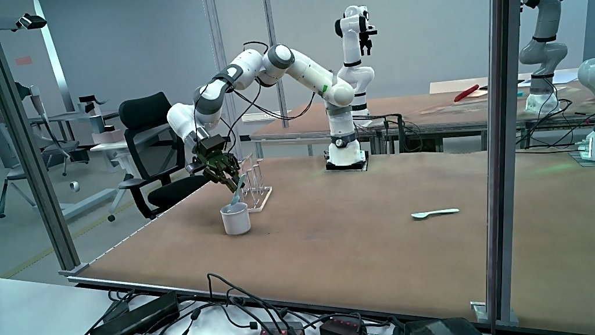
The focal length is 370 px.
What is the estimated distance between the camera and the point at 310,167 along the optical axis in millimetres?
1877

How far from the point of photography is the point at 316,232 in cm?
122.0

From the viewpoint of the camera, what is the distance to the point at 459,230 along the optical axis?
1.108 metres

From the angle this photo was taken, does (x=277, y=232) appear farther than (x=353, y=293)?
Yes

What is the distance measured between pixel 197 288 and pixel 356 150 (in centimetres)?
99.8

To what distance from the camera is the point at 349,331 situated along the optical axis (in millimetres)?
775

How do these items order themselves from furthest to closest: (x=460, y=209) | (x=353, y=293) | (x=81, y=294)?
(x=460, y=209)
(x=81, y=294)
(x=353, y=293)

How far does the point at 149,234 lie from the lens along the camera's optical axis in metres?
1.392

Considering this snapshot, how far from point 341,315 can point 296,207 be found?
0.656m

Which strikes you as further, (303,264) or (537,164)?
(537,164)

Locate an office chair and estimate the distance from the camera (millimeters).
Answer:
[167,153], 2929 millimeters

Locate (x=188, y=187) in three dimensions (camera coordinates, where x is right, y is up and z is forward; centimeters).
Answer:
(-78.6, -14.5, 270.3)

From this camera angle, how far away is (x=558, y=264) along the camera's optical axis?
0.898m

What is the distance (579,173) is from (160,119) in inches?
99.87

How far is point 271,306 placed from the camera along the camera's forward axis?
0.771 metres

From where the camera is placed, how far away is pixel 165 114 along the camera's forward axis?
9.264ft

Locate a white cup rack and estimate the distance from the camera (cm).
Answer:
(251, 158), 162.4 cm

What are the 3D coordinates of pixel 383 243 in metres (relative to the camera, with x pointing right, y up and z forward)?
(0.253, -0.224, 1.097)

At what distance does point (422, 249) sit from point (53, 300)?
1.075 metres
